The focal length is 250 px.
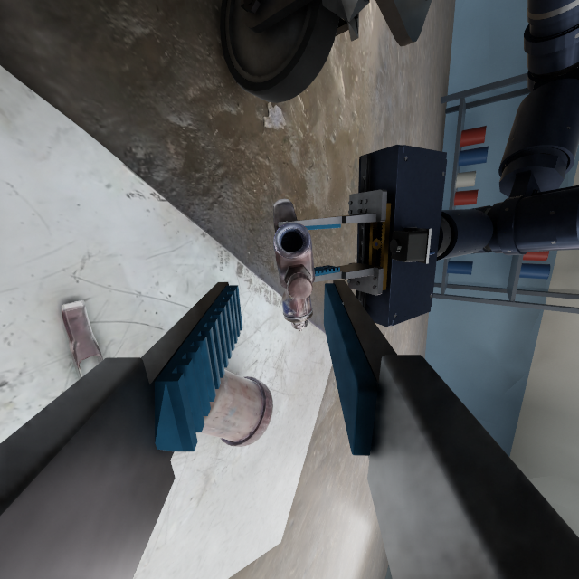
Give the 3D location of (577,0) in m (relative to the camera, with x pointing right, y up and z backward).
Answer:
(0.327, 0.328, -0.289)

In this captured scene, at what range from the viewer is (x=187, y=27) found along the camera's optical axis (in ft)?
1.031

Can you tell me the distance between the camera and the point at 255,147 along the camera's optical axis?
42.9 centimetres

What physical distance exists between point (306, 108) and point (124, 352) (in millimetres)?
562

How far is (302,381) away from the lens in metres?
0.639

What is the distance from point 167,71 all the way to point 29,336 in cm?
32.1

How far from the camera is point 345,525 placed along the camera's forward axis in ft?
3.558

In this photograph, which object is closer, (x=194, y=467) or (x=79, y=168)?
(x=79, y=168)

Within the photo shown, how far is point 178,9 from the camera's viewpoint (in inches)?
11.93

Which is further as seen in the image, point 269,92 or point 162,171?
point 269,92

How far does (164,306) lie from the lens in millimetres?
323

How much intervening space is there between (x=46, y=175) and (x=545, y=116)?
1.813 feet

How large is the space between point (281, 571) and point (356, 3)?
3.654 feet

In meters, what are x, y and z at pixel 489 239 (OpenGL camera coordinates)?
(0.244, 0.061, -0.309)

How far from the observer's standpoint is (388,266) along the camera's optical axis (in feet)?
0.763

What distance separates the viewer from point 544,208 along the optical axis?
0.900 ft

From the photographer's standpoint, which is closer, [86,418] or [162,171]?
[86,418]
